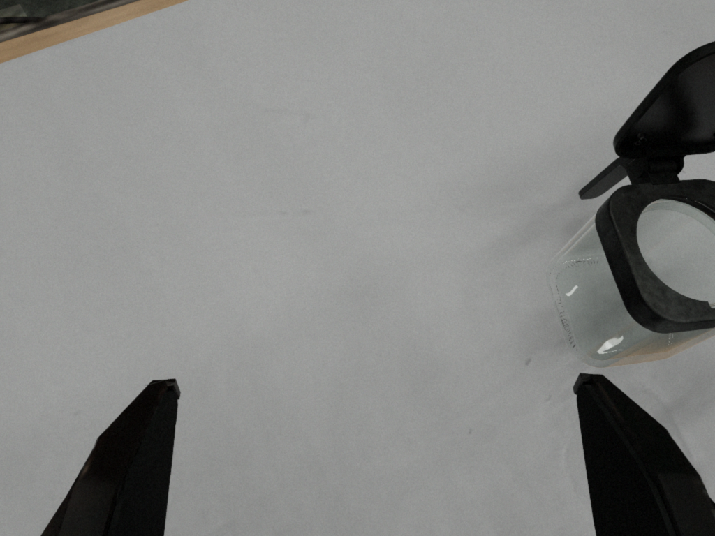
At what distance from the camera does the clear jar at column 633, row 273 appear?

28.2 cm.

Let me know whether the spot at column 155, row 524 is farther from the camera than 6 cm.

Yes.

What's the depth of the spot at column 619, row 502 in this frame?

10.7 cm.

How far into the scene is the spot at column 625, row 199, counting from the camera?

29.9 cm.

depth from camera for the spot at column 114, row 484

9.6 cm.

